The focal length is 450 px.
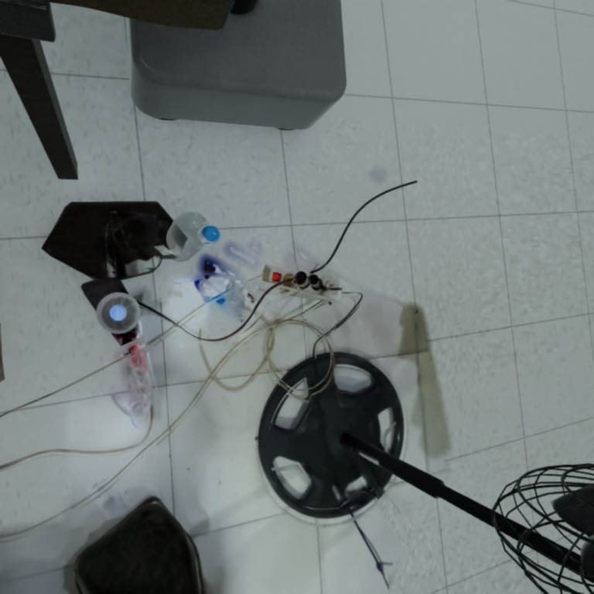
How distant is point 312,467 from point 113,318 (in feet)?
2.480

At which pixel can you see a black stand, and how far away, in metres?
(342,469), 1.329 metres

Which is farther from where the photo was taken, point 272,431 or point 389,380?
point 389,380

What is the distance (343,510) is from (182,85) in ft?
4.068

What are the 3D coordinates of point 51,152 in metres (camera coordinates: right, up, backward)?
(-0.516, 0.303, -0.937)

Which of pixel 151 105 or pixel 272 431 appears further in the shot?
pixel 272 431

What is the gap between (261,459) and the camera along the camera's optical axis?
1.264m

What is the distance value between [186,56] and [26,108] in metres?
0.389

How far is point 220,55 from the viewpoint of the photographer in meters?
1.011

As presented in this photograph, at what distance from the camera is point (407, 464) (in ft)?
3.338

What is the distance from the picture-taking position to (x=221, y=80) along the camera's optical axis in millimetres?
1012

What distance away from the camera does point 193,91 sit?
3.350 ft

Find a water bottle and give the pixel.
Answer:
[179,237]

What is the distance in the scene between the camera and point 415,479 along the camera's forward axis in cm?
95.9

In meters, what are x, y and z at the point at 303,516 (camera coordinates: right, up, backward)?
(0.019, -0.639, -1.299)

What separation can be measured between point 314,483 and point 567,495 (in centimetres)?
77.3

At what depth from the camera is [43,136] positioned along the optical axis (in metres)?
0.852

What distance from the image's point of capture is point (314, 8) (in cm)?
110.3

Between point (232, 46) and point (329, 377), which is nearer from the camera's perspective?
point (232, 46)
